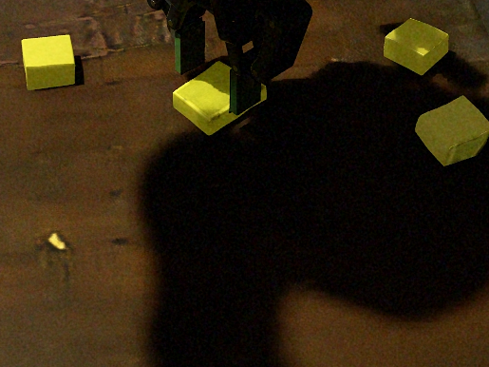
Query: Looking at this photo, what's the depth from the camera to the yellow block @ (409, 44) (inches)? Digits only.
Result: 32.1
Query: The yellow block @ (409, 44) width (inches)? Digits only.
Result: 1.7
